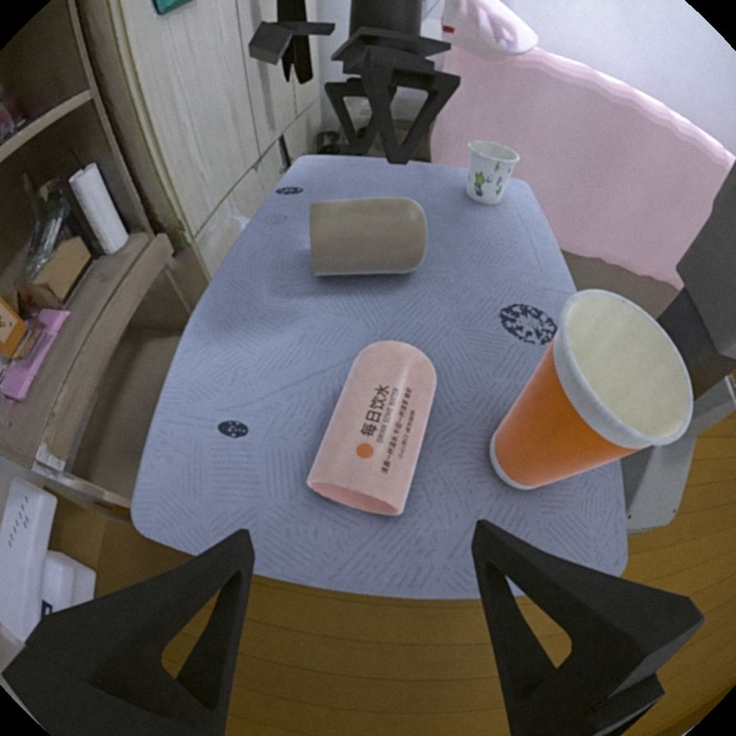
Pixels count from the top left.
distance from camera to the taupe cylindrical container seen at (x=364, y=241) (cm) = 27.8
the pink bottle seen at (x=354, y=463) → the white cylinder seen at (x=112, y=228) length (cm) = 63.2
the pink bottle seen at (x=354, y=463) camera depth (cm) = 17.3
camera proximity pixel (x=247, y=96) vs the orange paper cup seen at (x=634, y=393) = orange paper cup seen at (x=634, y=393)
the white cylinder seen at (x=112, y=228) distance from viewpoint (cm) = 45.8
the small carton seen at (x=60, y=269) depth (from camera) (cm) = 39.4
